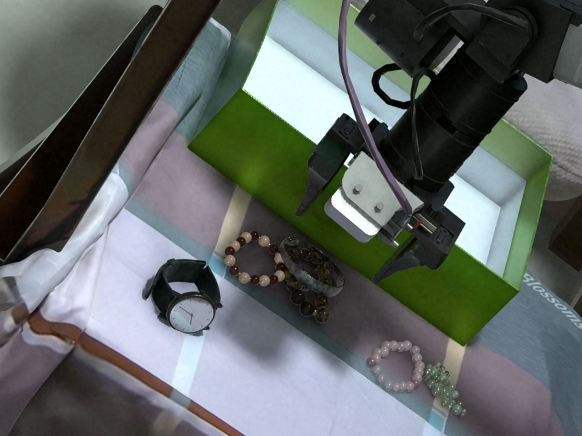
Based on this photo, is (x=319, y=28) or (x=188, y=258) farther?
(x=319, y=28)

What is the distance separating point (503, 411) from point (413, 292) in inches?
4.62

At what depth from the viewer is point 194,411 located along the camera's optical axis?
7.357 feet

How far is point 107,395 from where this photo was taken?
2.246 meters

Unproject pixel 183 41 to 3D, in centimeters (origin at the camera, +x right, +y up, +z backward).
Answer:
(-7.2, 11.8, -210.0)

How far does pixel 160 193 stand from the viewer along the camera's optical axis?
2385 mm

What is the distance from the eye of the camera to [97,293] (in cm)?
226.1

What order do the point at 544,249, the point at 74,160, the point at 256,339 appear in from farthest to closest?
1. the point at 544,249
2. the point at 256,339
3. the point at 74,160

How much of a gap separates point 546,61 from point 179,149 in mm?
343

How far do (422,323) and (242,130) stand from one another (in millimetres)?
216

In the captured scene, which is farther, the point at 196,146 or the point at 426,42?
the point at 196,146

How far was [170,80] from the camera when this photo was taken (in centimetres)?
235.8

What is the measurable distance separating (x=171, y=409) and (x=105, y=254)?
133 mm

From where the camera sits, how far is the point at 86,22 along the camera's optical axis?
3.216 metres

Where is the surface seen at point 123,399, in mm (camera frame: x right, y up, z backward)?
(-119, -130, -2244)

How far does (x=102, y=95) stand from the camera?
243.1 cm

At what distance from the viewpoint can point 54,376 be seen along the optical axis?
2251mm

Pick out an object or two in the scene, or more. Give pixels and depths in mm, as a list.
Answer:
- red cream bead bracelet [277, 277]: 2394 mm
- wooden chair [20, 194]: 2293 mm
- black watch [189, 313]: 2280 mm
- green bead bracelet [445, 401]: 2426 mm
- pink bead bracelet [410, 385]: 2410 mm
- silver bangle [319, 287]: 2403 mm
